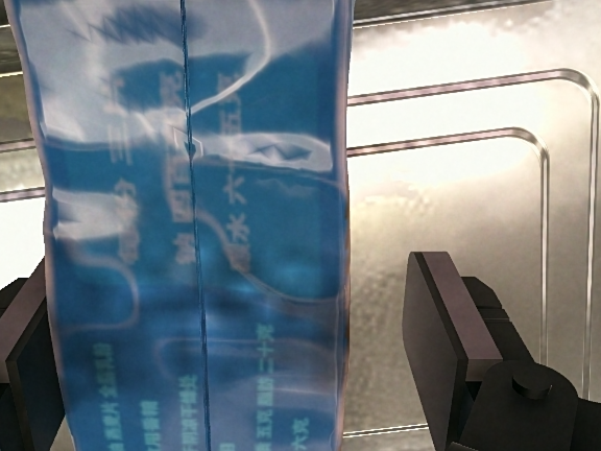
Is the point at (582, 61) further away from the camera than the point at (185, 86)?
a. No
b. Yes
b
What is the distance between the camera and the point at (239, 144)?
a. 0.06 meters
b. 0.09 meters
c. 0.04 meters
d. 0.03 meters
b
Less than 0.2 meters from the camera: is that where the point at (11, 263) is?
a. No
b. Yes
b
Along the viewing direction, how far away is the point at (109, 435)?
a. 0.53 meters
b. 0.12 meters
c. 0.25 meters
b
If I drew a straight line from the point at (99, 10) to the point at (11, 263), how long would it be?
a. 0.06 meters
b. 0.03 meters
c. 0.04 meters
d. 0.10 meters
d
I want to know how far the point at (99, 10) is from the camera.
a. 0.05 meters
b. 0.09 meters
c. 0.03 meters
b
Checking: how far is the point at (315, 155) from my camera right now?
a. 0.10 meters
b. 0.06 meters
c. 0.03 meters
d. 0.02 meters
a
